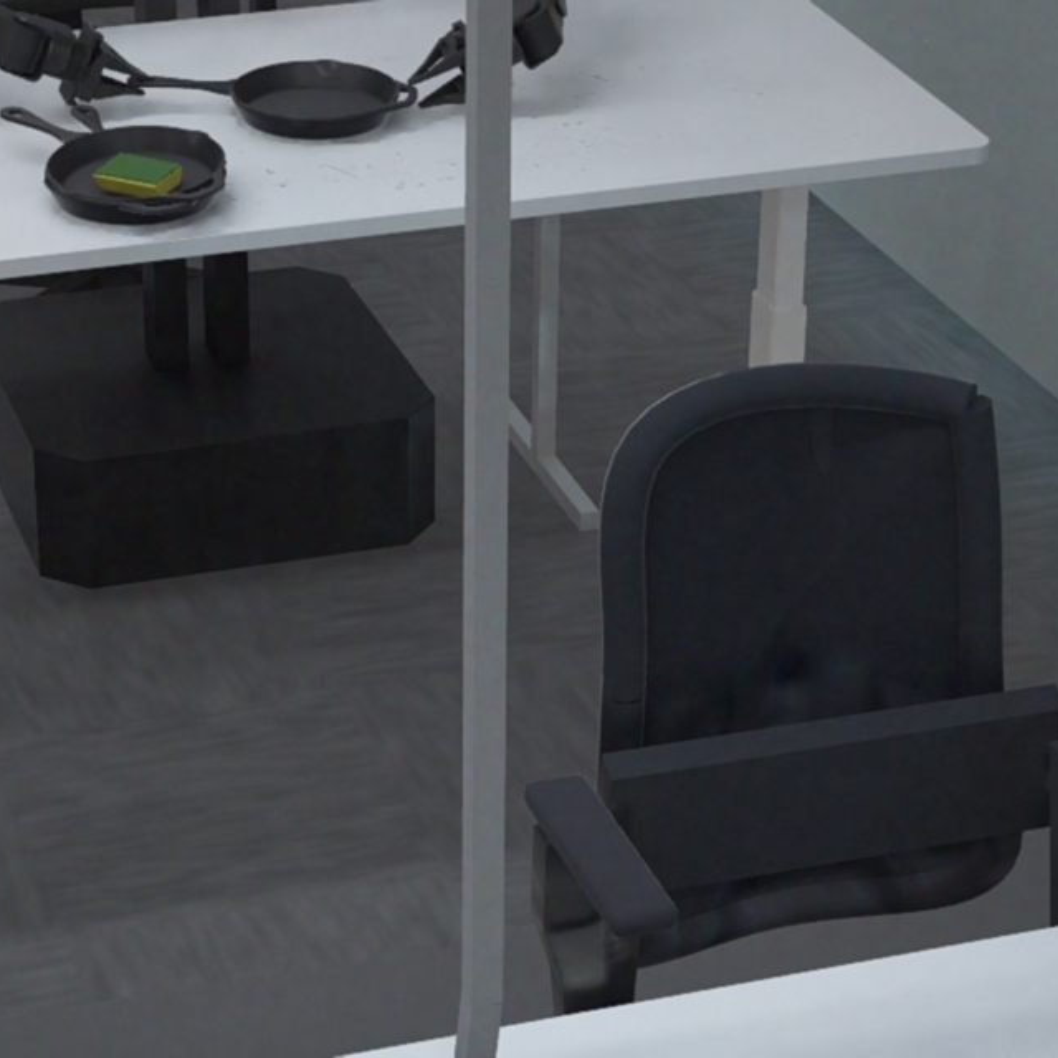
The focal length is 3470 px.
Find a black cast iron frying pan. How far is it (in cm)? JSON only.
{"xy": [334, 108], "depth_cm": 458.0}
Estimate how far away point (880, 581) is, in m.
3.261
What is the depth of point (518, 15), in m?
4.523
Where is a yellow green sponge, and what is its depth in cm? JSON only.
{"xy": [123, 176], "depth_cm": 425.2}
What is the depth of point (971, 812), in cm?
327.3
